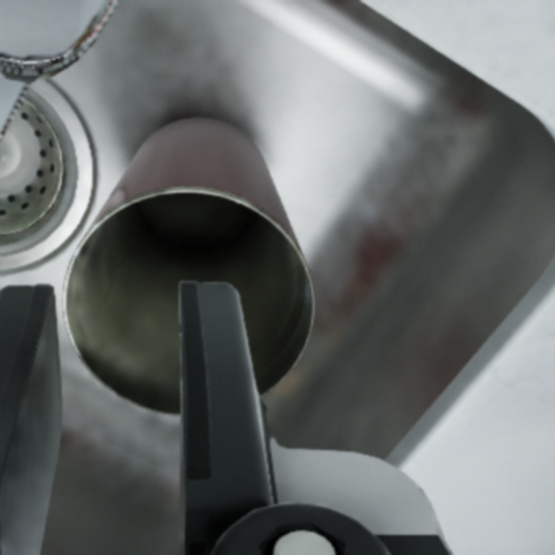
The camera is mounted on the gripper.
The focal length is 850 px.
Of point (133, 13) and point (96, 276), the fingertips are closer to point (96, 276).
